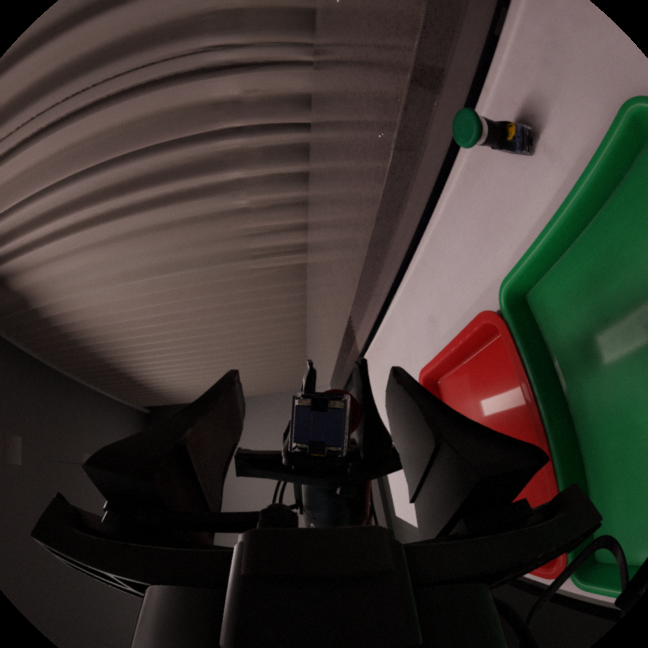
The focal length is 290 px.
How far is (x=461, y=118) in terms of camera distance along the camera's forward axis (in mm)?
182

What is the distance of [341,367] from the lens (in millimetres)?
1006

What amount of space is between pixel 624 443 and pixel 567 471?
0.06m

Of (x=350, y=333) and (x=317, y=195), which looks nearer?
(x=350, y=333)

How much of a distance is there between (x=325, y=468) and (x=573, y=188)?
286 mm

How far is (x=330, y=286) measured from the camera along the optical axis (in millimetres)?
856

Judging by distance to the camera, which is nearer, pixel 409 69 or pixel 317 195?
pixel 409 69

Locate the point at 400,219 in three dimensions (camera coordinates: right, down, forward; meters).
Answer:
(0.121, -0.165, 0.423)

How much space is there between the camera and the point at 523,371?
224 mm

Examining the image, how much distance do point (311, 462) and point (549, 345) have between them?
23.8 centimetres

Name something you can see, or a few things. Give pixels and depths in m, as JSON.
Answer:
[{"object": "green button", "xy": [486, 135], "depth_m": 0.179}, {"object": "red button", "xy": [322, 419], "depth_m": 0.140}]

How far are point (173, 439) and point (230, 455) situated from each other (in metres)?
0.04

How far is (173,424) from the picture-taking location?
7.0 cm

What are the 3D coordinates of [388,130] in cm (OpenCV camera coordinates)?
(7.7, -22.9, 28.3)

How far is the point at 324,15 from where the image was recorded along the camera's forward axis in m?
0.38

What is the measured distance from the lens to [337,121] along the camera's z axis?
0.48 meters

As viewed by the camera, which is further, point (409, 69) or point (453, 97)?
point (453, 97)

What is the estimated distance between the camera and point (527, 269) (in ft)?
0.70
